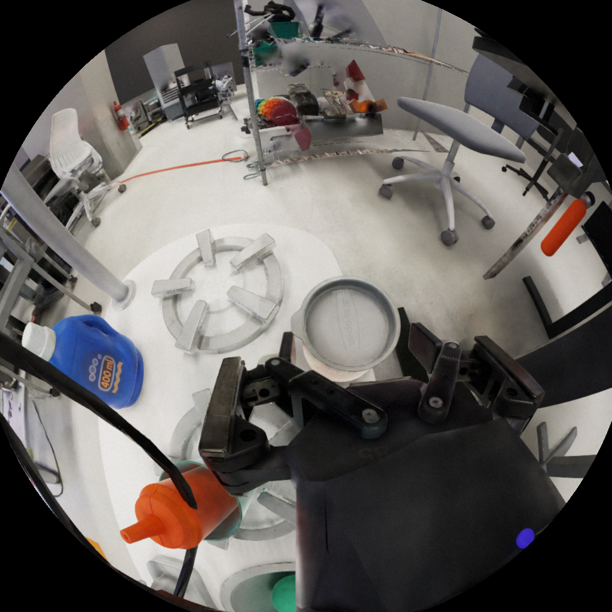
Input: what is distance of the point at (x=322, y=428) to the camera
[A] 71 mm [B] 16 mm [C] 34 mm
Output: [A]
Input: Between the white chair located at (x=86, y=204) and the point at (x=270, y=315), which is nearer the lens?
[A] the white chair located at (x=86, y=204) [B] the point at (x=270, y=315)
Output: [B]
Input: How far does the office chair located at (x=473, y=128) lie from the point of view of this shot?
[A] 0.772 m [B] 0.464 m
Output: [B]
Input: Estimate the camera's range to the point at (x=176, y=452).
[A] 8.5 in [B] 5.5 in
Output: [B]
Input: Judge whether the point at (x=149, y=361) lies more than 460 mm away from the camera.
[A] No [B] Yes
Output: [A]
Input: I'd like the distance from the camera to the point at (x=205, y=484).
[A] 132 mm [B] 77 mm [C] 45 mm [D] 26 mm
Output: [B]
